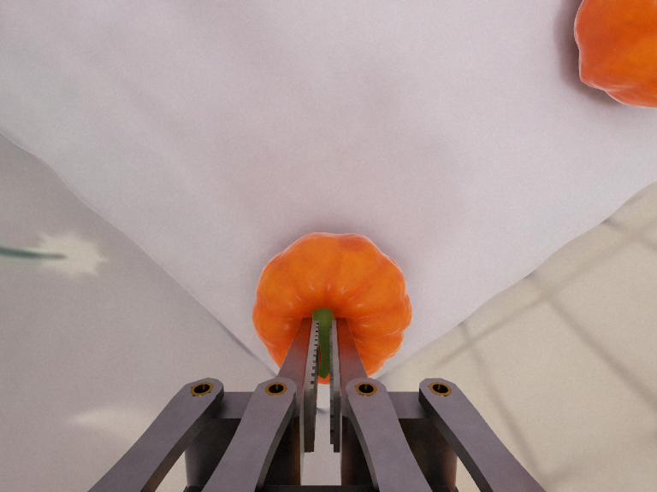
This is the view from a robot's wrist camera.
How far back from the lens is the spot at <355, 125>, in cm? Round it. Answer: about 17 cm
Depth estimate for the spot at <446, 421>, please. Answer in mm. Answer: about 72 mm
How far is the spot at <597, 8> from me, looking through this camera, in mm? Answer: about 123 mm
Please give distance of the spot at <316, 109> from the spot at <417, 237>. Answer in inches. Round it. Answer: about 4 in
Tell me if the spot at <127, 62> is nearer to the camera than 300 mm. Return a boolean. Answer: true
